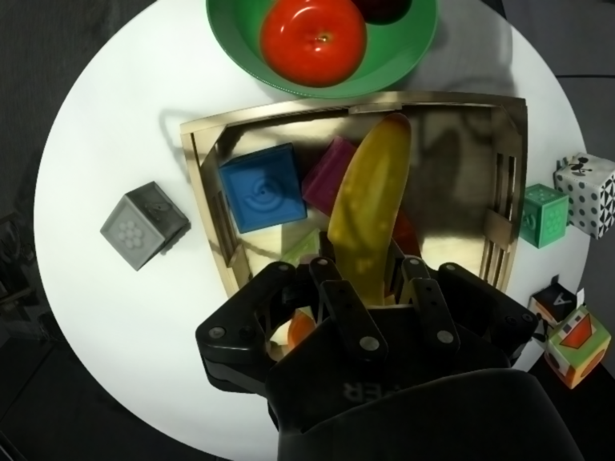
(1) Estimate the camera's range to the red fruit located at (x=319, y=50). Answer in inches. Answer in JSON.
Solution: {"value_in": 5.5}
(2) Need depth of the blue block located at (x=277, y=180) from the camera. Answer in inches. Answer in JSON.
Solution: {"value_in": 7.6}
(3) camera to the spot at pixel (x=299, y=223) distance pls
Answer in inches. Answer in JSON.
Solution: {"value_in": 10.2}
